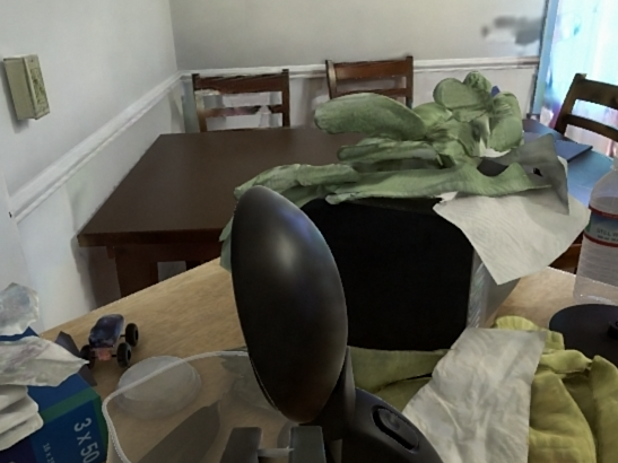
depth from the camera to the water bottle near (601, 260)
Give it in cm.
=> 67.9 cm
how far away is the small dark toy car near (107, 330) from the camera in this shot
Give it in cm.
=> 63.2 cm
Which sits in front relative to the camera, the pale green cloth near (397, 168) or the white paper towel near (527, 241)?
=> the white paper towel
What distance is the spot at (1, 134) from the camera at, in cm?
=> 106.6 cm
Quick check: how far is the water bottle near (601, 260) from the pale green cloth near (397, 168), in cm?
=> 29.0 cm
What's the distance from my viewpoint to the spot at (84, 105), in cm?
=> 149.6 cm
